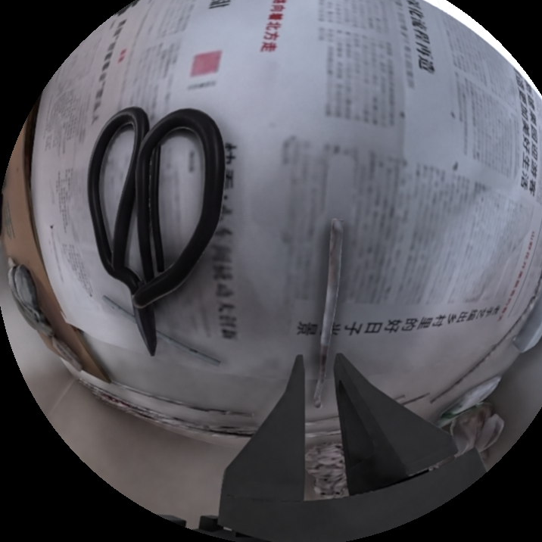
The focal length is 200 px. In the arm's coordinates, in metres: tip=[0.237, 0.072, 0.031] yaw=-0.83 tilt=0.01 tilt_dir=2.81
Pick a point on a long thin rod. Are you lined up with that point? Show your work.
Long thin rod: pixel (448, 390)
Where the gripper would land: (316, 344)
Offset right in the image ≈ 0.167 m
Offset up in the image ≈ -0.109 m
Image right, in the arm's axes = (cos(yaw), sin(yaw)) = (cos(-0.83), sin(-0.83)) = (0.675, -0.738)
Image up, in the arm's axes = (-sin(yaw), cos(yaw)) = (0.738, 0.675)
Move = offset right × image right + offset up × image up = 0.167 × (0.675, -0.738) + (-0.109) × (0.738, 0.675) = (0.032, -0.197) m
Target = tip + move = (0.237, 0.072) + (0.032, -0.197) = (0.269, -0.125) m
Length of the move = √(0.032² + (-0.197)²) = 0.200 m
Lined up (within 0.02 m)? 0.200 ≥ 0.02, so no
